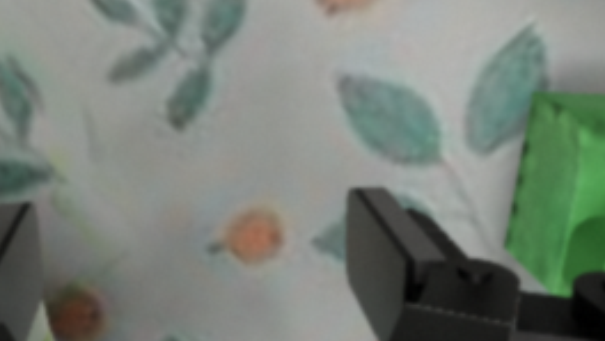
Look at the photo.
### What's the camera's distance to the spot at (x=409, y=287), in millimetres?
120

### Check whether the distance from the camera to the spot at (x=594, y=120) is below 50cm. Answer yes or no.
Yes

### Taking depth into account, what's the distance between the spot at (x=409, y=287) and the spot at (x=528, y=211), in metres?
0.167

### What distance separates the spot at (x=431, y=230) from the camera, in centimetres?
14.2

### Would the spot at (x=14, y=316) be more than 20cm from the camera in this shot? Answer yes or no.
No

